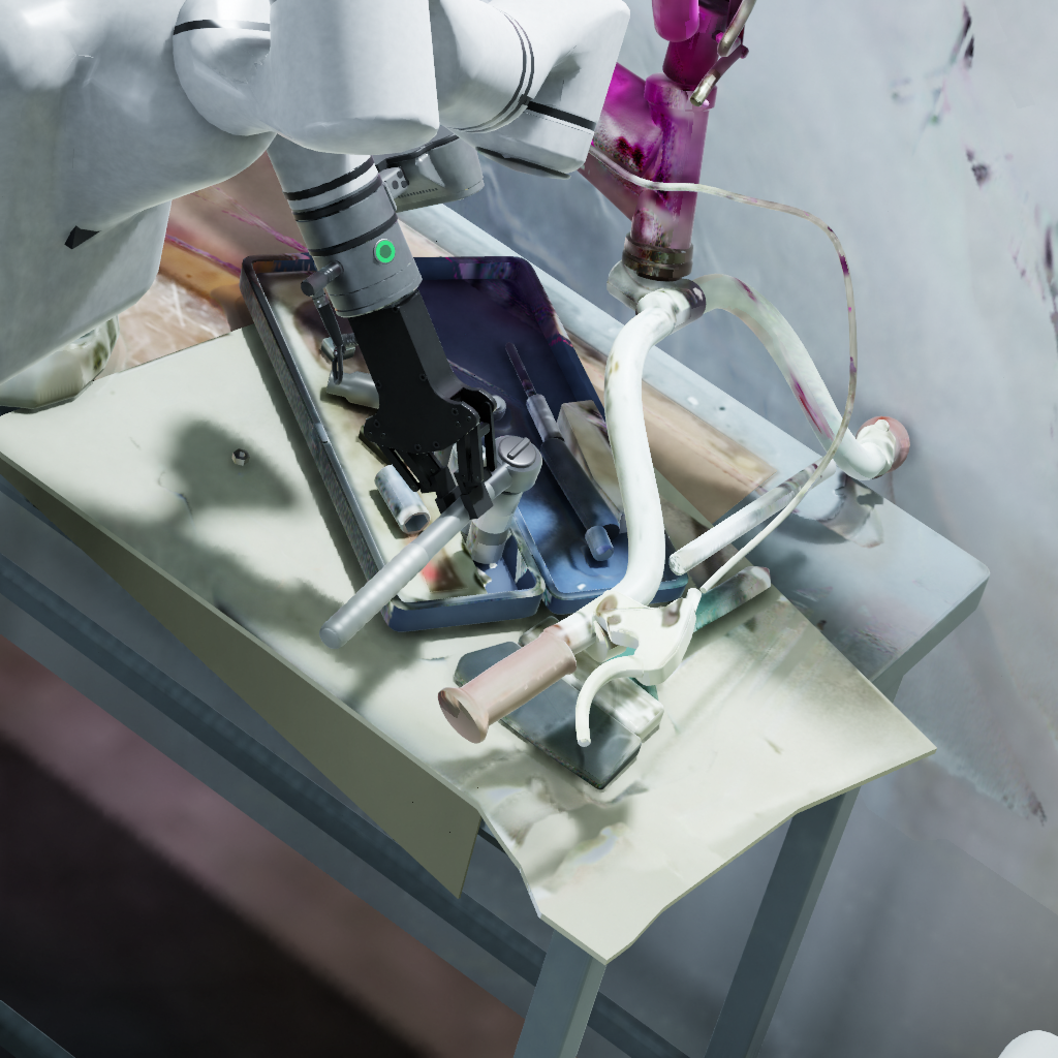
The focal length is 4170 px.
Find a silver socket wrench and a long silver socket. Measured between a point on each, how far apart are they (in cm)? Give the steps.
Silver socket wrench: at (397, 570), depth ≈ 250.5 cm
Long silver socket: at (391, 491), depth ≈ 266.9 cm
Gap in the image plane ≈ 5.0 cm
Depth gap = 266.9 - 250.5 = 16.4 cm
Distance = sqrt(gap in the image plane^2 + depth gap^2) = sqrt(5.0^2 + 16.4^2) = 17.1 cm
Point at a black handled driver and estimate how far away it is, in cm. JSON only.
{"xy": [588, 510], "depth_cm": 271.2}
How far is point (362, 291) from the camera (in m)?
2.50
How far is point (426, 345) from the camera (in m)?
2.52
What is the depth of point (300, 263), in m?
2.83
